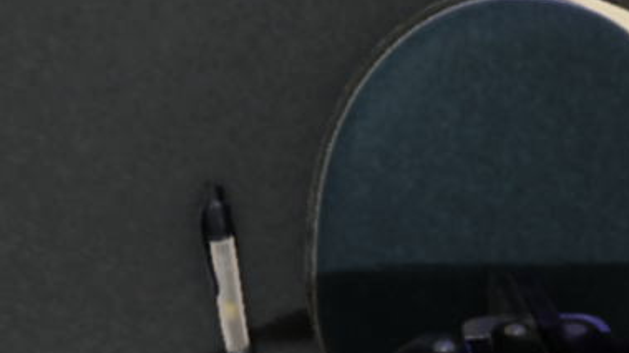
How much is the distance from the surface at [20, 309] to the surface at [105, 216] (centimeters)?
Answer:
6cm
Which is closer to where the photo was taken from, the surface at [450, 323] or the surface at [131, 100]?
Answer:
The surface at [450, 323]
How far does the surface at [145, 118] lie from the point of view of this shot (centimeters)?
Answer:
24cm
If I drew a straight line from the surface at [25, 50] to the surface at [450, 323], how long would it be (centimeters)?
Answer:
21cm
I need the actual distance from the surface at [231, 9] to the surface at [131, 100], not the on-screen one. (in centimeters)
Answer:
6cm
